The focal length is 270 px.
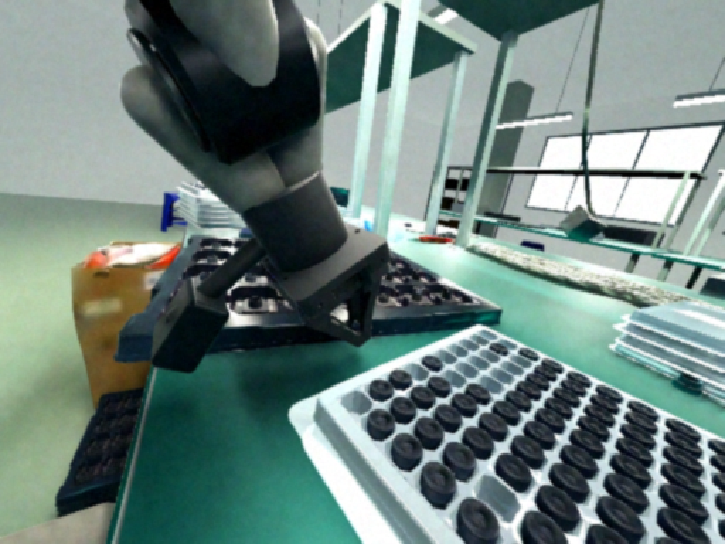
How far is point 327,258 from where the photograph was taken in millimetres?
169

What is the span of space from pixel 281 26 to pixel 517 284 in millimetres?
620

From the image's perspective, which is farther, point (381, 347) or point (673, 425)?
point (381, 347)

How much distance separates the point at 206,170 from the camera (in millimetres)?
121

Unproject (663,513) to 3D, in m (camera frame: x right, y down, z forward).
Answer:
(0.126, 0.101, 0.114)

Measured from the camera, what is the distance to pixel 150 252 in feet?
3.195

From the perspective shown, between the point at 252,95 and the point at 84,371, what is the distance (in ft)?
5.317

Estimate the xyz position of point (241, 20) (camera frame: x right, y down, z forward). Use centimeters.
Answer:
(-3.6, -7.5, 8.1)

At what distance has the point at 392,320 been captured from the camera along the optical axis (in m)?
0.291

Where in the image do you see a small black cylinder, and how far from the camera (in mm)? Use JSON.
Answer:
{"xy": [381, 429], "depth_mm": 133}

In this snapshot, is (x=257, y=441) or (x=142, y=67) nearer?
(x=142, y=67)

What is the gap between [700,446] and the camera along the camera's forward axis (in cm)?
15.4

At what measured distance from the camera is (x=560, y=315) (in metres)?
0.436

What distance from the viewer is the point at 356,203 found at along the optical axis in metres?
0.870

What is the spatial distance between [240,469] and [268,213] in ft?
0.443

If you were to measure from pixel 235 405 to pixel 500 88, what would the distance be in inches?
39.61

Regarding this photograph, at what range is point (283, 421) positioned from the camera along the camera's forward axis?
17.3cm

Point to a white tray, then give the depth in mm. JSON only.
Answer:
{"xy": [392, 513], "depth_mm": 110}
